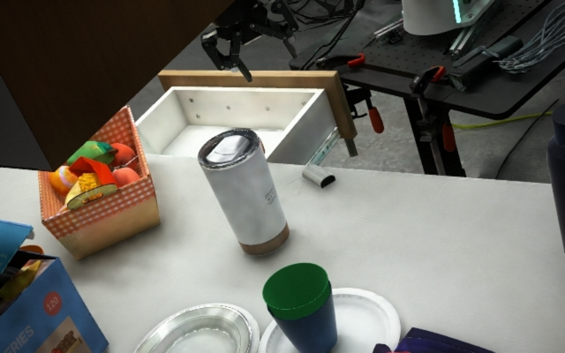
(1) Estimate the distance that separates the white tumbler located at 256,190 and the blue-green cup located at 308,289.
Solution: About 0.18 m.
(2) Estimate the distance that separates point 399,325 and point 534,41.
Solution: About 0.89 m.
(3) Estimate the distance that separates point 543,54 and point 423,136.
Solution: About 0.27 m.
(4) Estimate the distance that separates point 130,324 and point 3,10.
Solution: About 0.76 m.
